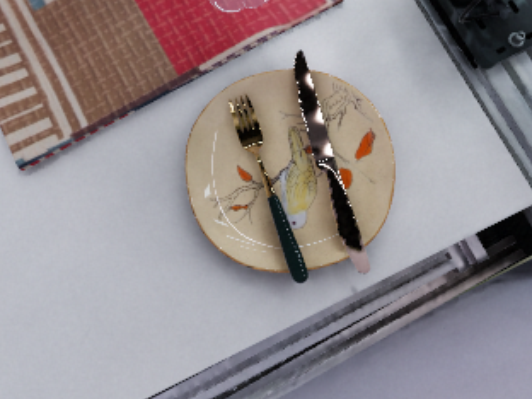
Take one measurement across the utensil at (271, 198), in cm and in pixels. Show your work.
Physical size ≈ 15.7 cm
Endpoints: (249, 131), (299, 282)
Apparent size = √((299 − 249)² + (282 − 131)²) = 159 px
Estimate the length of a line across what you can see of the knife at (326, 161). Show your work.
Physical size ≈ 21.0 cm
Endpoints: (294, 59), (361, 272)
Apparent size = √((361 − 294)² + (272 − 59)²) = 223 px
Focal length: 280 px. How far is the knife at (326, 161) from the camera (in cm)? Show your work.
Depth = focal length × physical size ÷ apparent size = 280 × 21.0 ÷ 223 = 26.4 cm
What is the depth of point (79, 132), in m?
0.300
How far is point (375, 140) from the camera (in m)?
0.276
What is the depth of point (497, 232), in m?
0.361
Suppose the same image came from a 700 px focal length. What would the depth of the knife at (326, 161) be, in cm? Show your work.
Depth = focal length × physical size ÷ apparent size = 700 × 21.0 ÷ 223 = 65.9 cm
